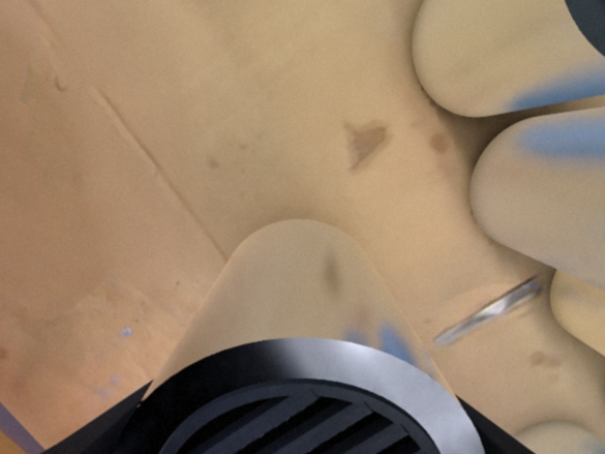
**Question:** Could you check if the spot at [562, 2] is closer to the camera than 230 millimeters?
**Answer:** Yes

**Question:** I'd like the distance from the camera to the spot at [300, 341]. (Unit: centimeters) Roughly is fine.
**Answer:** 6 centimeters

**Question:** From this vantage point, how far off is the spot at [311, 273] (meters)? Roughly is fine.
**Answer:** 0.10 meters

